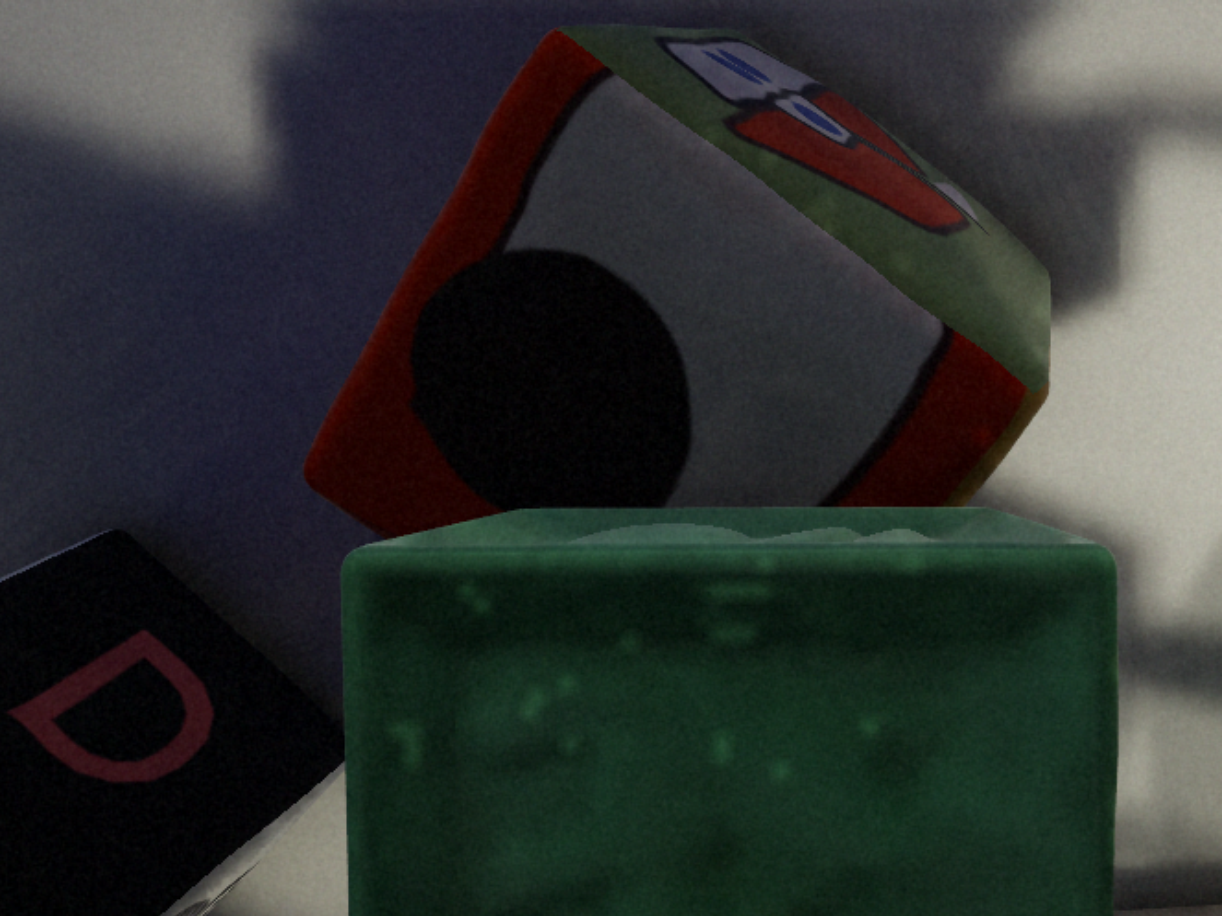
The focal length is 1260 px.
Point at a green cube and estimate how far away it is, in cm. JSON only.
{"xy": [767, 889], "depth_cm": 9.1}
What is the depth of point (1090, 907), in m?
0.087
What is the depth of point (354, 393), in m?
0.171
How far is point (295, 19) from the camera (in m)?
0.242
